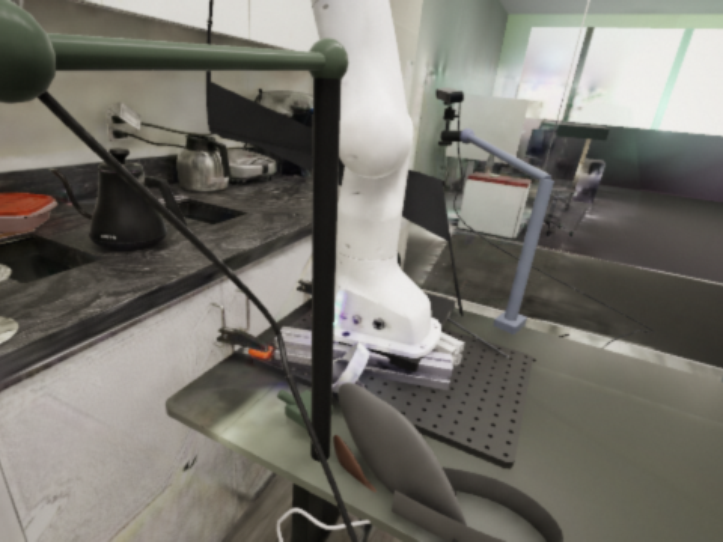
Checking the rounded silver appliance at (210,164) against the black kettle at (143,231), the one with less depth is the black kettle.
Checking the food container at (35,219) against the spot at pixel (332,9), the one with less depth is the spot at pixel (332,9).
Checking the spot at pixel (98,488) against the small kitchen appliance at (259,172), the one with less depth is the spot at pixel (98,488).
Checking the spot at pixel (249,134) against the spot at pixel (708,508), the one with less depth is the spot at pixel (708,508).
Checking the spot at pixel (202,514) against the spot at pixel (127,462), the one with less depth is the spot at pixel (127,462).
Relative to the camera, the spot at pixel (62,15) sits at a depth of 1.004 meters.
